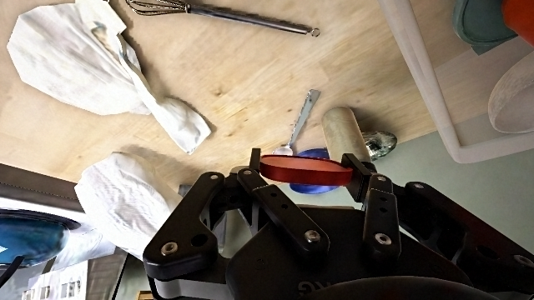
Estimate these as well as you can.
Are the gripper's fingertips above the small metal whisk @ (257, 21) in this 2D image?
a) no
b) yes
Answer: a) no
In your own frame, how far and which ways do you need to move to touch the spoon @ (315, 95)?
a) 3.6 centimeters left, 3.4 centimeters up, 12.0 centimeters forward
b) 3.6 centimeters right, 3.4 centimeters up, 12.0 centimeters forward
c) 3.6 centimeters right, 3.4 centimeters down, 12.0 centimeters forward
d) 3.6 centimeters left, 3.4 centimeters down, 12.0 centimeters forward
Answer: b) 3.6 centimeters right, 3.4 centimeters up, 12.0 centimeters forward
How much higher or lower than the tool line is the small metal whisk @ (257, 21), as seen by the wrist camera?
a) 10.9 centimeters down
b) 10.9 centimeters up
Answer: b) 10.9 centimeters up
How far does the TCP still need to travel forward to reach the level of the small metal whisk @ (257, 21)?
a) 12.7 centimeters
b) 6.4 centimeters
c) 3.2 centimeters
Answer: b) 6.4 centimeters
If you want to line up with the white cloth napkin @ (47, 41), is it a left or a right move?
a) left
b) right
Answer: a) left
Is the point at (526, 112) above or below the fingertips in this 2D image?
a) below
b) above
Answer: b) above
